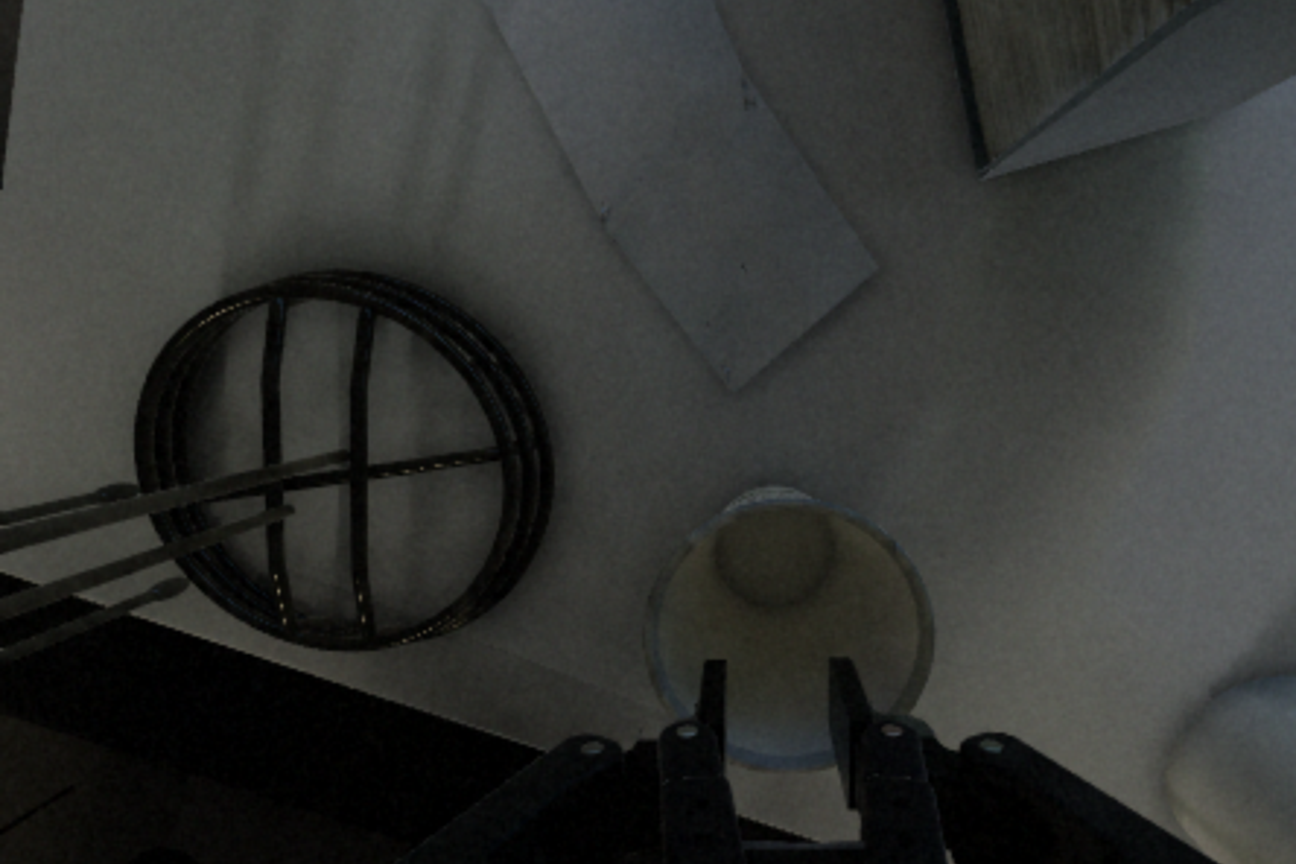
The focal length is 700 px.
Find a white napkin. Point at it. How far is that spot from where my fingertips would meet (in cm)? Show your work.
Where the fingertips would meet: pixel (779, 692), depth: about 18.9 cm
White napkin: pixel (716, 249), depth: about 29.3 cm
Forward = object depth - fingertip depth = 29.3 - 18.9 = 10.4 cm
Right of the fingertips: about -2.2 cm
Down from the fingertips: about -16.0 cm
Distance = sqrt(forward^2 + right^2 + down^2) = sqrt(10.4^2 + (-2.2)^2 + (-16.0)^2) = 19.2 cm
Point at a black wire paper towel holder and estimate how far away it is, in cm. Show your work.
Location: (164, 401)
Opposite edges: (266, 283), (280, 638)
Span in pixels = sqrt((280 - 266)^2 + (638 - 283)^2) = 355 px
True span: about 14.6 cm
Distance from the camera = focal length * true span / span in pixels = 700 * 14.6 / 355 = 28.8 cm
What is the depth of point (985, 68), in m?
0.260
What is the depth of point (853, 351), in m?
0.304
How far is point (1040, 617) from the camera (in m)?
0.331
